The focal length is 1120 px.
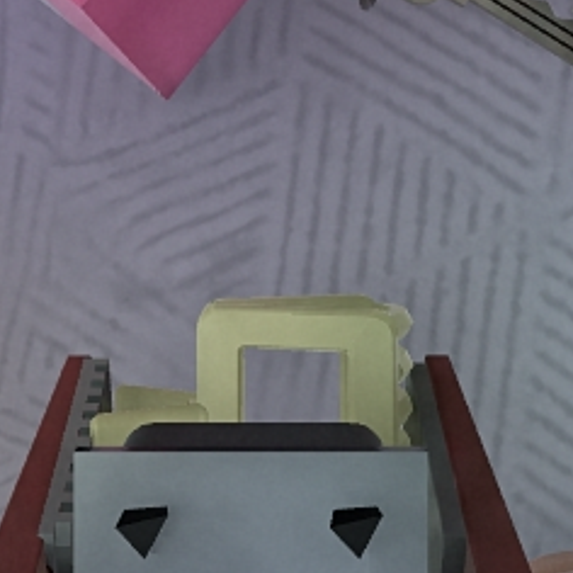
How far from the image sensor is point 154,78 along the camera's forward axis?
19.0 cm

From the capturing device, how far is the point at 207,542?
0.287 ft

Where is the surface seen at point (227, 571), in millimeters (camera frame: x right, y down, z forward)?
(-5, 22, 88)

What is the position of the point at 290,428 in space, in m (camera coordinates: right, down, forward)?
(0.000, 0.013, 0.102)

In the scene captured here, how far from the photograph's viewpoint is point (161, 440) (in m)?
0.10

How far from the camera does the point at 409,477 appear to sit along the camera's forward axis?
0.09m

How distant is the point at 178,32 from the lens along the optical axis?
7.06 inches

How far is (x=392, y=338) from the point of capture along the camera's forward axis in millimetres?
164

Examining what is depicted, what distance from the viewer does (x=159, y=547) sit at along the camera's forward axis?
0.287 feet

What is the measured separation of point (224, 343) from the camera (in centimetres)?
17.1

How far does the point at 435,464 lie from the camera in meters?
0.16
